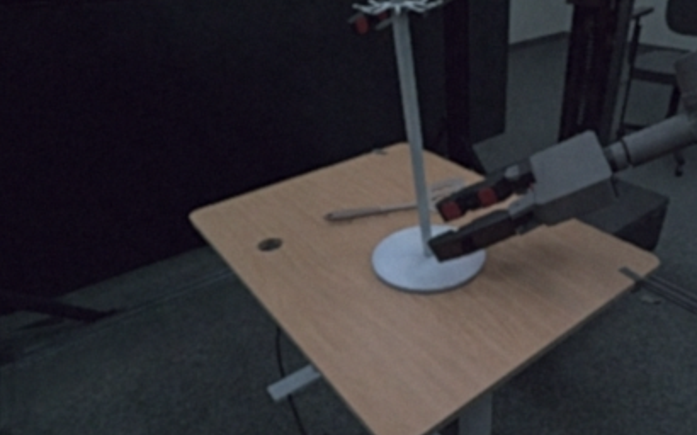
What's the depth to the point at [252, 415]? 54.4 in
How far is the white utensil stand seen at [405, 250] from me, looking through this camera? 34.8 in
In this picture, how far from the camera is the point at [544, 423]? 45.1 in
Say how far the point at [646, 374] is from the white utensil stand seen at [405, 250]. 36.8 in
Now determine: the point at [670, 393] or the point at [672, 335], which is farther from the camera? the point at [672, 335]
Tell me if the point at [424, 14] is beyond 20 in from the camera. yes
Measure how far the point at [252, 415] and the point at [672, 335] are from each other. 52.6 in
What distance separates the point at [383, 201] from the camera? 43.0 in
